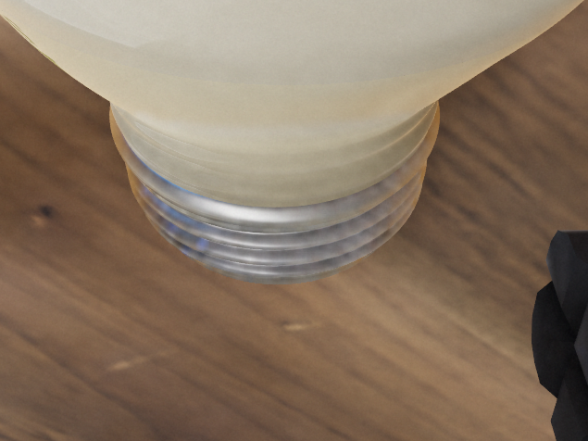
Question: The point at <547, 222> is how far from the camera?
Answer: 144 mm.

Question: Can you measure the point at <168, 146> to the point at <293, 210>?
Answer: 14 mm.

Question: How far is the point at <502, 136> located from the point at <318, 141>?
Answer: 68 mm.

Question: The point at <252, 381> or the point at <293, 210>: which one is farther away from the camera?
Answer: The point at <252, 381>.

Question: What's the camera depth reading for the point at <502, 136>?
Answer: 132 mm.

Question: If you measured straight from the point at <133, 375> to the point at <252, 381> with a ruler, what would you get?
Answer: 24 mm.

